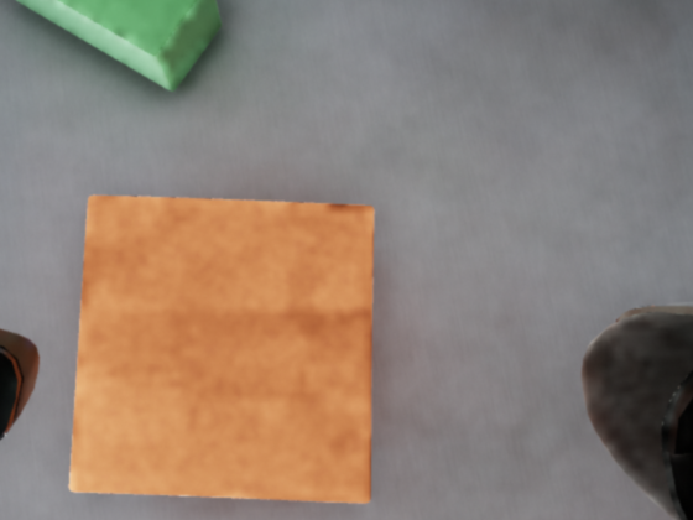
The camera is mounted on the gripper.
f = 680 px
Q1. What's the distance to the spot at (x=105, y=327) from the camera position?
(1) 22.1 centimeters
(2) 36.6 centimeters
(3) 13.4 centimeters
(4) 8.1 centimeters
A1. 3

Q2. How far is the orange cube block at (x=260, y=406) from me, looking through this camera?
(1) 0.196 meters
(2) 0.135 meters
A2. 2

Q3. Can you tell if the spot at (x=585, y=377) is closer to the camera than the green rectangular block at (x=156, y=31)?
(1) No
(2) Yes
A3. 2

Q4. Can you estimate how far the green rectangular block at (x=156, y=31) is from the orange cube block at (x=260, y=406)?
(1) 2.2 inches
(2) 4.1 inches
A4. 2

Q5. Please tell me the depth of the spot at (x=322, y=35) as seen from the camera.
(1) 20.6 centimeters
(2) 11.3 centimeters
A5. 1

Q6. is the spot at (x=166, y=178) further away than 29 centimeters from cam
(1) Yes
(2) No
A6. 2

